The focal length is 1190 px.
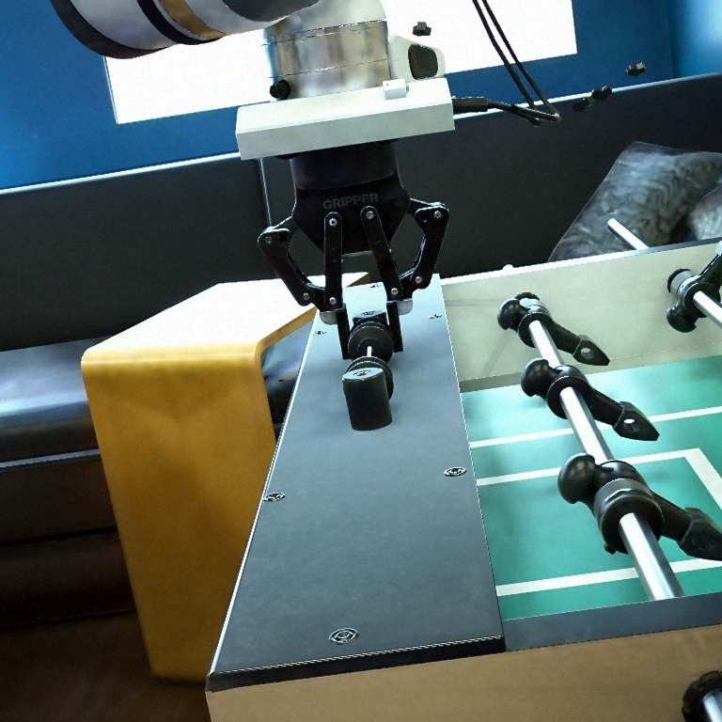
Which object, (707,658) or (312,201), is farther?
(312,201)

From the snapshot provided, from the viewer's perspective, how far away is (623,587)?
723 millimetres

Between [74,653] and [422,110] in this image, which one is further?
[74,653]

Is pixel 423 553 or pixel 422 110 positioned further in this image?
pixel 422 110

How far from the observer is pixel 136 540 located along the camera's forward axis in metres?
2.174

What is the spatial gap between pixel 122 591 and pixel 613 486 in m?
2.058

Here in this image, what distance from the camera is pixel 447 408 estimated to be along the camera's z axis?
737 mm

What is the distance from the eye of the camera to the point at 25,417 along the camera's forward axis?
96.25 inches

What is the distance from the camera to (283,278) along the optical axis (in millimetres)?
837

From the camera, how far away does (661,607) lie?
46.7cm

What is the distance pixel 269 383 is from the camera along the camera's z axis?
2402 mm

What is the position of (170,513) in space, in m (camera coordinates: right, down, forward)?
(-0.340, 0.273, 2.125)

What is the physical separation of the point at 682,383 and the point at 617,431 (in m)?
0.252

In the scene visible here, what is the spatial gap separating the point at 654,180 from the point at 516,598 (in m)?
1.970

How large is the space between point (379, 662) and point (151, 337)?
172.4 centimetres

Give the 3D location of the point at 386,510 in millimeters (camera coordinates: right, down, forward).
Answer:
(13, 74, 593)

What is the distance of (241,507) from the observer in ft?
6.761

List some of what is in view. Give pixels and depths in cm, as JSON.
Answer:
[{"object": "black score counter", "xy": [375, 406], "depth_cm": 71.5}, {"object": "foosball rod", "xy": [560, 385], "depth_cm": 84.6}]
